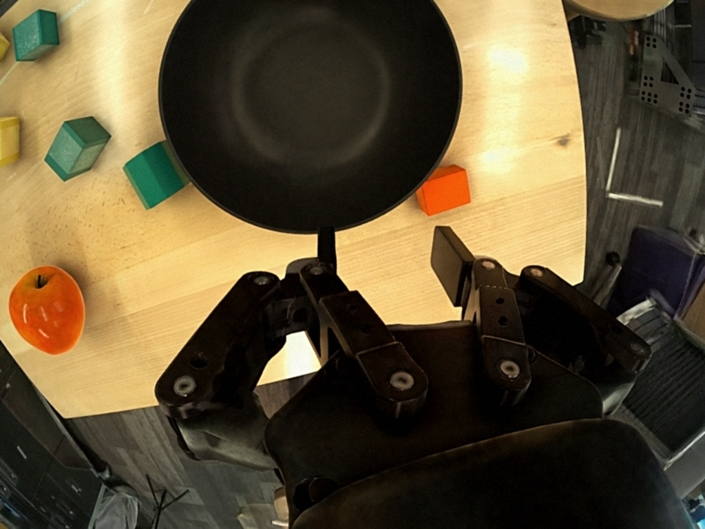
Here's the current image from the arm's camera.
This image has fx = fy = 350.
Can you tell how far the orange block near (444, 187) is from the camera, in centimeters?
Approximately 24.9 cm.
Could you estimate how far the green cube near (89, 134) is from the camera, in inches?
Approximately 7.6 in.
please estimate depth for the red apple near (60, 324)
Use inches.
Approximately 8.7 in.
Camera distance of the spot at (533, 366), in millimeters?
Approximately 81 mm.
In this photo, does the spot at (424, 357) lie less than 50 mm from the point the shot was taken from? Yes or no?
No.
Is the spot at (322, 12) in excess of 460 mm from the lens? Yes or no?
No.
